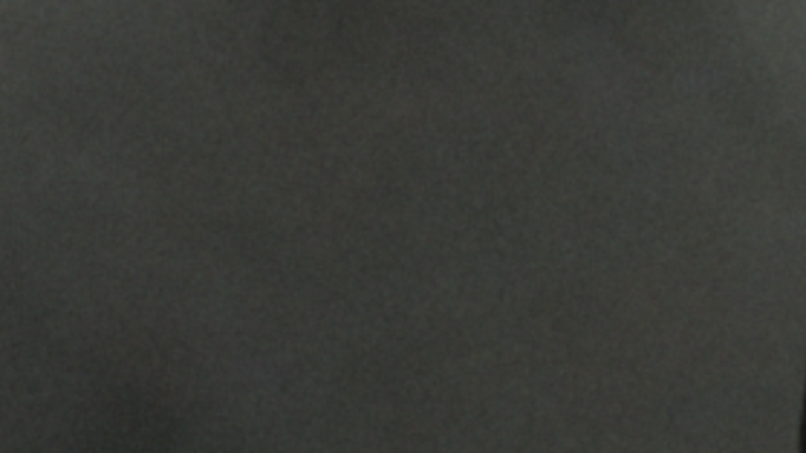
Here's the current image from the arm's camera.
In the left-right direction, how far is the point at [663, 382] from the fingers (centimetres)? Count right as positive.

8.1

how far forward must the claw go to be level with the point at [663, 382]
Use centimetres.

14.5

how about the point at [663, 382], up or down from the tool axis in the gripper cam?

down

